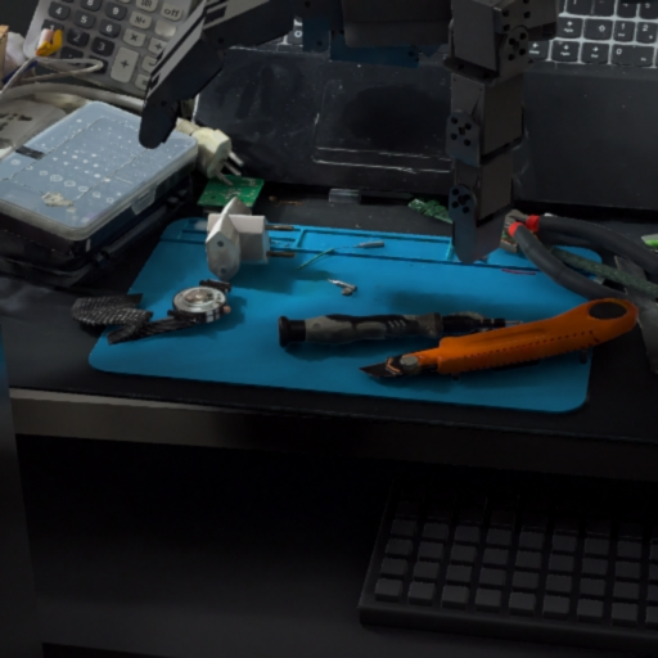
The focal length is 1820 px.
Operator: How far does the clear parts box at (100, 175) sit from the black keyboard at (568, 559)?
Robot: around 0.396 meters
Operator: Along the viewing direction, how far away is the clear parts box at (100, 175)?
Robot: around 1.190 meters
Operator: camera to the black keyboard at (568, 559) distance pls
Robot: around 1.050 meters
